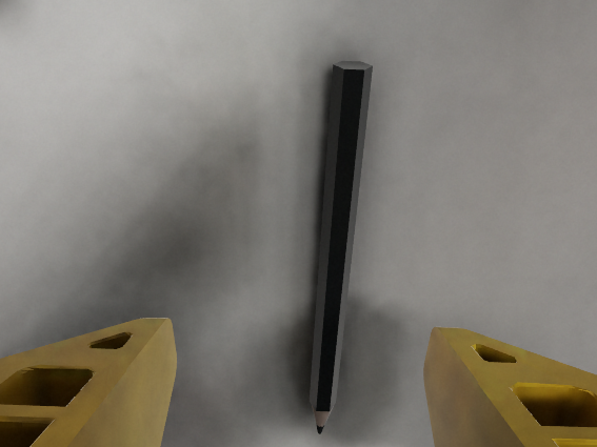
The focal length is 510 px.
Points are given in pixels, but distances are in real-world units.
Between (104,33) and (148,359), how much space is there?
61 mm

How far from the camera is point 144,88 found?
10.2 cm

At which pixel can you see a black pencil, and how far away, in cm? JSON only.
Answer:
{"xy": [333, 267], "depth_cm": 11.5}

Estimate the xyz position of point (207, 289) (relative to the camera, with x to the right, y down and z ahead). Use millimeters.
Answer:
(-23, 17, 127)

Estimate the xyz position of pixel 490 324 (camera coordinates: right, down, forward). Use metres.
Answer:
(0.049, 0.026, 0.131)

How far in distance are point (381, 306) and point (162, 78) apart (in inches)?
2.94

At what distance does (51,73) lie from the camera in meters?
0.10

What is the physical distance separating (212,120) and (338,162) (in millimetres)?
27

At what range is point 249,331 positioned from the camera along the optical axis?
0.13 meters

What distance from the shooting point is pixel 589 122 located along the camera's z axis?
10.4 cm

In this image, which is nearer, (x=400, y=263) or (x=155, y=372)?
(x=155, y=372)

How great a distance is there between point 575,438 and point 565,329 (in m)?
0.08

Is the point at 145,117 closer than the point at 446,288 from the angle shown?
Yes

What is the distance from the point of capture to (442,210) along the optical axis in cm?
11.5

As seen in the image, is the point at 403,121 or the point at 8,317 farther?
the point at 8,317

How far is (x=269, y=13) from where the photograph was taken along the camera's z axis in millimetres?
94

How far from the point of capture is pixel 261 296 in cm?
12.8

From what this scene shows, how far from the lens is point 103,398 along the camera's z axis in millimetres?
66
